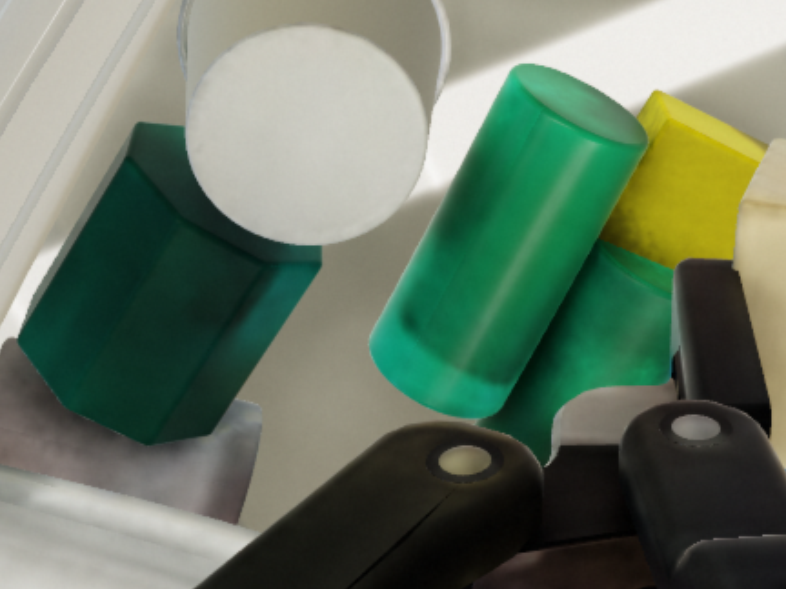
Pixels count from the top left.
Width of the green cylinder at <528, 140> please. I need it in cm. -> The green cylinder at <528, 140> is approximately 2.8 centimetres in width.
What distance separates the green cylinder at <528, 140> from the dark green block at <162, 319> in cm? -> The Euclidean distance from the green cylinder at <528, 140> to the dark green block at <162, 319> measures 7.0 centimetres.
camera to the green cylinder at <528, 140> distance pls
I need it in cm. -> The z-distance from the camera to the green cylinder at <528, 140> is 27.4 centimetres.
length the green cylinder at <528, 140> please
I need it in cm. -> The estimate for the length of the green cylinder at <528, 140> is 6.7 centimetres.
